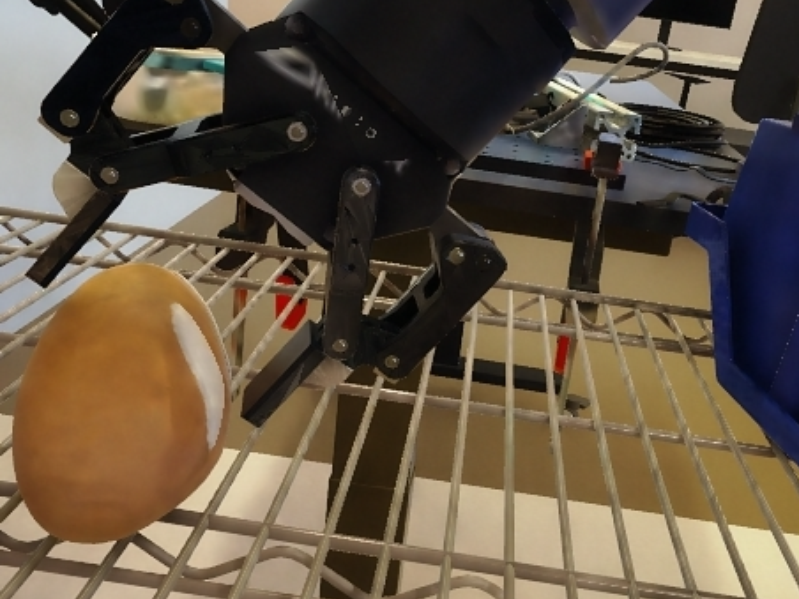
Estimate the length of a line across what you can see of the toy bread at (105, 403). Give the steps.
Physical span ≈ 6.3 cm
Edges: (16, 403), (231, 403)
Span in the image = 231 − 16 = 215 px
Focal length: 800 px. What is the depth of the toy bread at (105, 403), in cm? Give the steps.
Distance = focal length × physical span ÷ span in the image = 800 × 6.3 ÷ 215 = 23.4 cm
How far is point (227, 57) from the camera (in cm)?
23.8
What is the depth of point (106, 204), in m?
0.24
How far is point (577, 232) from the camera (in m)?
0.62
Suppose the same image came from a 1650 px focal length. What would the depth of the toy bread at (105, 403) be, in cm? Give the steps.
Distance = focal length × physical span ÷ span in the image = 1650 × 6.3 ÷ 215 = 48.3 cm
